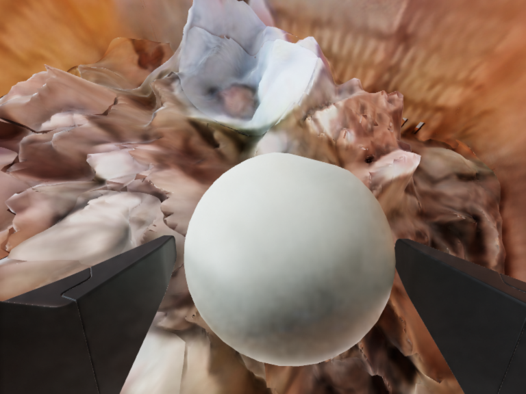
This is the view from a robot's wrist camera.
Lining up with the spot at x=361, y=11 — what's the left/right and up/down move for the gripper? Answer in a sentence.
5.5 cm to the right and 11.2 cm up should do it.
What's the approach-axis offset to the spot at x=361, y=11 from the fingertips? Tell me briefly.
11.5 cm forward.
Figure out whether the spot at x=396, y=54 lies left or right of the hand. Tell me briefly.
Should be right.
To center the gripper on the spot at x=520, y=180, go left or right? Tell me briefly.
Should be right.
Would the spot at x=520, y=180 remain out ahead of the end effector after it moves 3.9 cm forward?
Yes.
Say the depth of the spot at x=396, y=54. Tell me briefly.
Approximately 20.4 cm.
